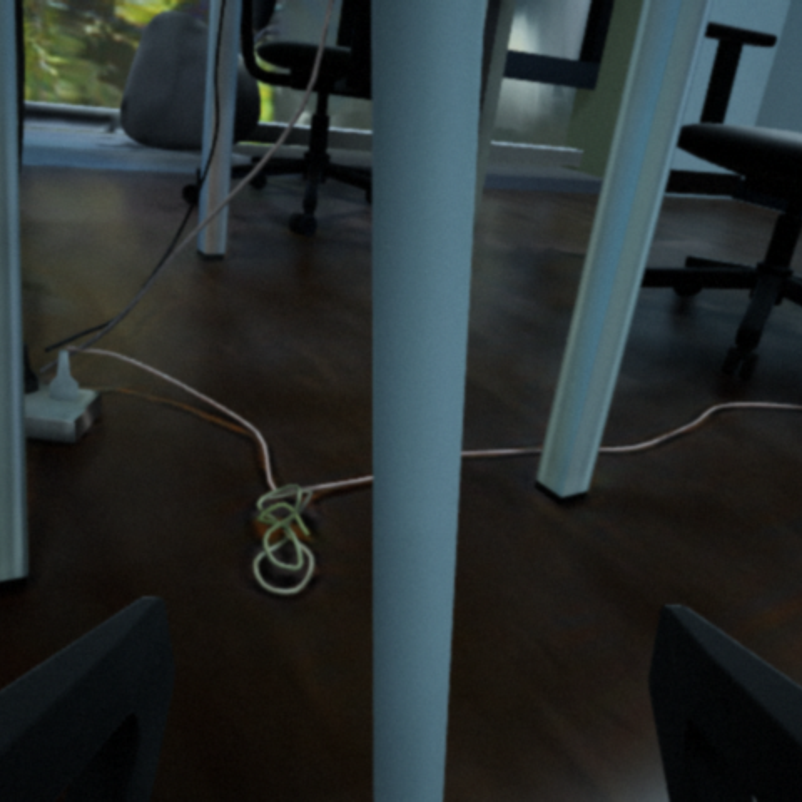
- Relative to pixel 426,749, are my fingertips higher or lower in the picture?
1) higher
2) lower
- 1) higher
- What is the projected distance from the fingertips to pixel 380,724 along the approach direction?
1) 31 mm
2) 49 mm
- 2) 49 mm
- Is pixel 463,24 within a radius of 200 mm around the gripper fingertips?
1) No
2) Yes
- 2) Yes
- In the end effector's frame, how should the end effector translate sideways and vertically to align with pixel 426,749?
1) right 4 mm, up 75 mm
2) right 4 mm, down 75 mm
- 2) right 4 mm, down 75 mm
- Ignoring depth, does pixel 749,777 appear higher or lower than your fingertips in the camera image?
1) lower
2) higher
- 1) lower
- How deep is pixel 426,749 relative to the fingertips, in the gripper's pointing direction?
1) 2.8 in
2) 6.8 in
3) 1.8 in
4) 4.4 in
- 3) 1.8 in
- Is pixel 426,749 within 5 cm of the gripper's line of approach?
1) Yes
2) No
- 2) No
